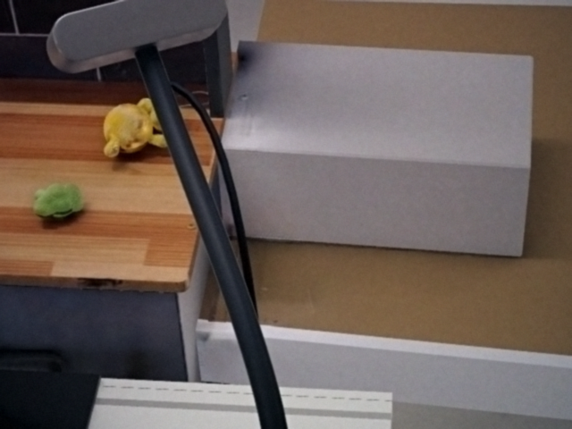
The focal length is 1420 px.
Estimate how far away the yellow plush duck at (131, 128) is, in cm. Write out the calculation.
True size ≈ 3.9 cm
Edge pixels: (127, 103), (136, 150)
Size in pixels = √((136 - 127)² + (150 - 103)²) = 48 px
Distance = focal length · true size / size in pixels = 1420 · 3.9 / 48 = 115.4 cm
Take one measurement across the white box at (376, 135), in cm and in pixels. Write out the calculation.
True size ≈ 18.7 cm
Edge pixels: (370, 245), (381, 48)
Size in pixels = √((381 - 370)² + (245 - 48)²) = 197 px
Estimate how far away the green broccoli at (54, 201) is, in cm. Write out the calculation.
True size ≈ 3.7 cm
Edge pixels: (35, 201), (82, 201)
Size in pixels = 82 - 35 = 47 px
Distance = focal length · true size / size in pixels = 1420 · 3.7 / 47 = 111.8 cm
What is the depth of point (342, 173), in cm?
121.6
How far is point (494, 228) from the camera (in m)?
1.231
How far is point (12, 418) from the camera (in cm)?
94.8
